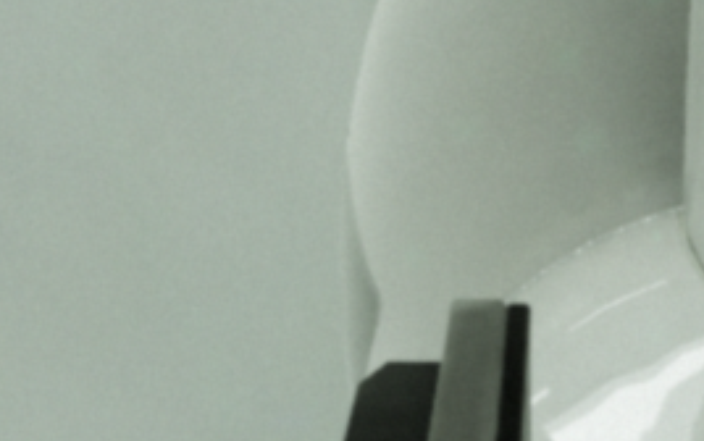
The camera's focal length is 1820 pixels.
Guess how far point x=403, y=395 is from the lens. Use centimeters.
Approx. 14.6 cm.
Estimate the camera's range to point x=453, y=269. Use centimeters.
Approx. 24.1 cm.
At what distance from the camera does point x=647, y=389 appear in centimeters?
Approx. 21.6 cm.
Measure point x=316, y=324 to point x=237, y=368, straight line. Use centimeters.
Approx. 2.5 cm.
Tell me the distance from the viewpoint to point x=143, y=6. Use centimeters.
Approx. 45.4 cm.
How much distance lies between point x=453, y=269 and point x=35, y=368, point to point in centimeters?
Approx. 27.6 cm.
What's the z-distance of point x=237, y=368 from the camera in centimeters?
Approx. 49.0 cm.
